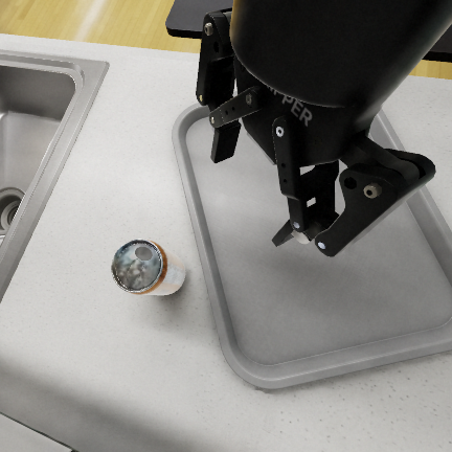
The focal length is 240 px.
Q1. In the real world, how wide is the can (centimeters)? Leave out the unit.
A1. 5.5

